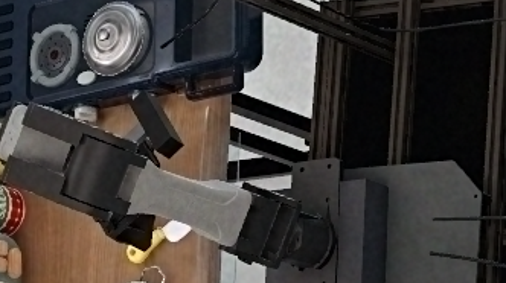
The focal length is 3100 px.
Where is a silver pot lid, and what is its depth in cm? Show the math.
Position in the image: (118, 20)
Endpoints: (96, 72), (130, 4)
Span in the image = sqrt((130 - 96)^2 + (72 - 4)^2) = 76 px
True span: about 9.4 cm
Depth = focal length * true span / span in the image = 3100 * 9.4 / 76 = 383.4 cm
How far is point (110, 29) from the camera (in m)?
3.803
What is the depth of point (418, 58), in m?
3.718
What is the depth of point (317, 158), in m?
3.720
